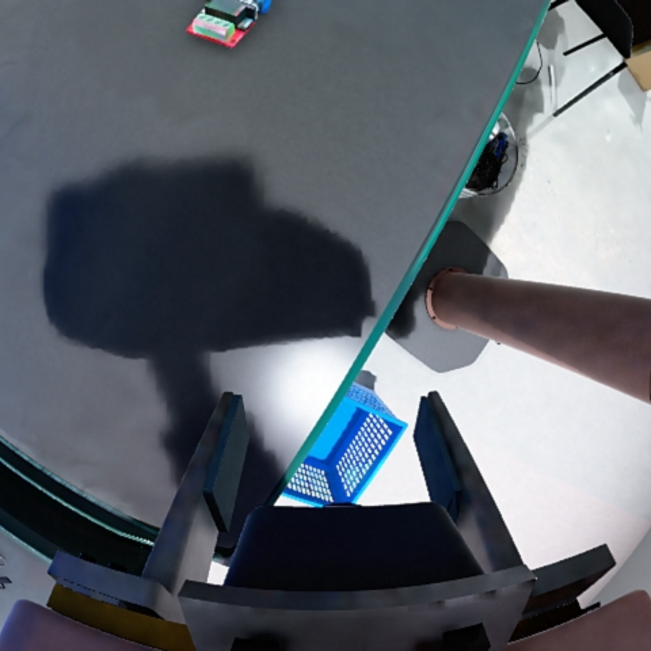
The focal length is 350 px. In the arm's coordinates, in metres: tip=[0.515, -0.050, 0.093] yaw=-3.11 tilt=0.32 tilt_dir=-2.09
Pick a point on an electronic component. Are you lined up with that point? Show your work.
Electronic component: at (229, 22)
Where the gripper would land: (308, 367)
Offset right in the image ~ -0.044 m
Offset up in the image ~ 0.188 m
Image right, in the arm's axes = (cos(yaw), sin(yaw)) = (cos(-3.11), sin(-3.11)) = (-1.000, -0.032)
Image up, in the arm's axes = (-sin(yaw), cos(yaw)) = (0.032, -1.000)
Move = offset right * image right + offset up * image up = -0.044 * (-1.000, -0.032) + 0.188 * (0.032, -1.000) = (0.050, -0.187) m
Goal = tip + move = (0.515, -0.050) + (0.050, -0.187) = (0.565, -0.237) m
Length of the move = sqrt(0.050**2 + (-0.187)**2) = 0.194 m
Lined up (within 0.02 m)? 0.194 >= 0.02, so no
